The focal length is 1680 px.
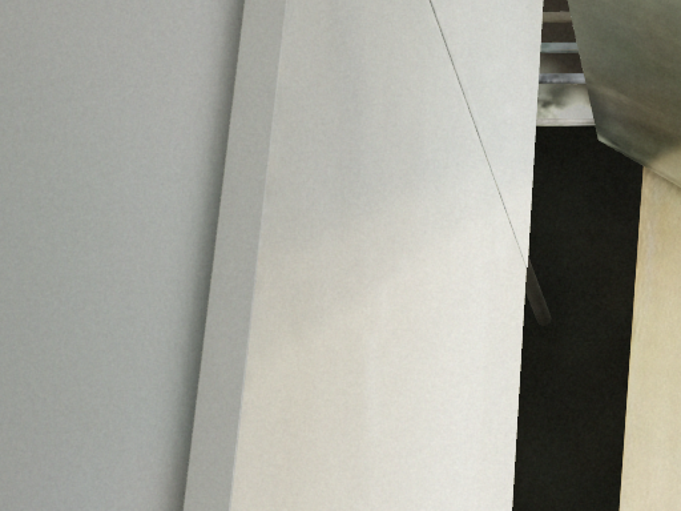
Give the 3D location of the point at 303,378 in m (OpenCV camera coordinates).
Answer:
(-0.015, 0.051, 0.702)

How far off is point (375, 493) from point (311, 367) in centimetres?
14.9

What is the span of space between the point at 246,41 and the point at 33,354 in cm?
14.8

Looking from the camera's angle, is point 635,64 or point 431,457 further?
point 635,64

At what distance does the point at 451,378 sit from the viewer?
41.53 inches

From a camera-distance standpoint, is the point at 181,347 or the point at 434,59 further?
the point at 434,59

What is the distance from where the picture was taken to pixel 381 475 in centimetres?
85.4

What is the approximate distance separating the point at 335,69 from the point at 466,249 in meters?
0.372

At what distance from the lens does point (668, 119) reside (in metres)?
1.720

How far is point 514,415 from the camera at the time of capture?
1.343 meters

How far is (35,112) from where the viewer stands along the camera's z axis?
687 mm

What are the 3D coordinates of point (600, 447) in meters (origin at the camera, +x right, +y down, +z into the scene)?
(0.418, 0.309, 2.703)

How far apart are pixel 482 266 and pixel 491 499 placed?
18.1cm

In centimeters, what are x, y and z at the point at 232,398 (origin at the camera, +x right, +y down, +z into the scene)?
(-4.0, 5.3, 61.8)

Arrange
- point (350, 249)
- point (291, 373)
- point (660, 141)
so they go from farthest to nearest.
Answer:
point (660, 141)
point (350, 249)
point (291, 373)

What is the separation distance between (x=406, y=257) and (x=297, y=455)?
23.7 centimetres

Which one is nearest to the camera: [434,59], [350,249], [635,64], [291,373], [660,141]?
[291,373]

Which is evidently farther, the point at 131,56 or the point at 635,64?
the point at 635,64

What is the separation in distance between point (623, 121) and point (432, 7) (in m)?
0.875

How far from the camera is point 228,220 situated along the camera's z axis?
642mm

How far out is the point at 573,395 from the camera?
107.92 inches

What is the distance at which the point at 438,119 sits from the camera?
997 mm

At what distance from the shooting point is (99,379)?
641mm
